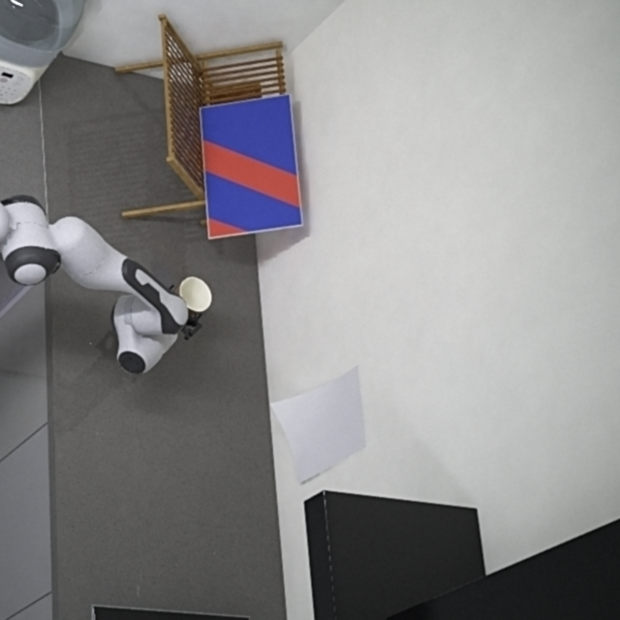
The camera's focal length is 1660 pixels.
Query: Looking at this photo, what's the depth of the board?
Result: 424cm.
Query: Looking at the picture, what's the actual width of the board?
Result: 24cm.
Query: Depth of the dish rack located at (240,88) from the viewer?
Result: 456cm.
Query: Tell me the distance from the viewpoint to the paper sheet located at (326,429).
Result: 404cm.
